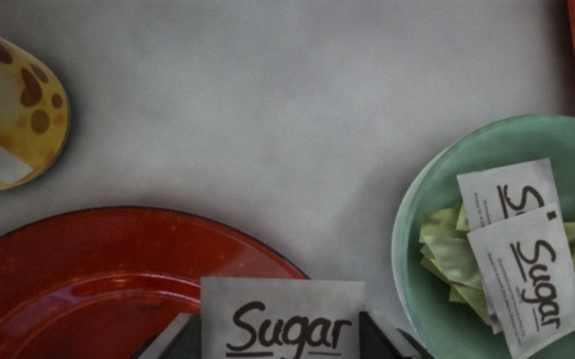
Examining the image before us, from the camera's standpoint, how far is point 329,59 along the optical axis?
18.7 cm

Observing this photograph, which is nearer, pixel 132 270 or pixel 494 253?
pixel 494 253

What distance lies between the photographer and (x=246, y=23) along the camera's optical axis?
18.8cm

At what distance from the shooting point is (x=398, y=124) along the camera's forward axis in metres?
0.185

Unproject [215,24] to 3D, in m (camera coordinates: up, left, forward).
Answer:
(0.090, 0.042, 0.187)

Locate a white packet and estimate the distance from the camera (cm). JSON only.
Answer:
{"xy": [527, 249], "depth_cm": 13.7}

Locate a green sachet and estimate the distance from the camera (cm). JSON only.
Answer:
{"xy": [464, 261], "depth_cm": 14.2}

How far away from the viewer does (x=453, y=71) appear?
0.188 meters

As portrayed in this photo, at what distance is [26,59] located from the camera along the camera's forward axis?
154mm

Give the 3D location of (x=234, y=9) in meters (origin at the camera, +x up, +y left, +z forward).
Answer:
(0.100, 0.031, 0.188)

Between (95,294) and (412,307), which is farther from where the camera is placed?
(95,294)

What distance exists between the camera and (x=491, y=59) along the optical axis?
18.9 centimetres

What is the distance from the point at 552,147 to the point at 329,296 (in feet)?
0.425

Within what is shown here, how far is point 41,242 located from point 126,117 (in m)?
0.076

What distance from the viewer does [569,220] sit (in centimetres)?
16.6

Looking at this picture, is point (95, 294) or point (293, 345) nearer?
point (293, 345)

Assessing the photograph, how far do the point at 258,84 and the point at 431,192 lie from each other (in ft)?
0.370

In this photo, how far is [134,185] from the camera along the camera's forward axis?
0.180 m

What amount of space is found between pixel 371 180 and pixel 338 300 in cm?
9.0
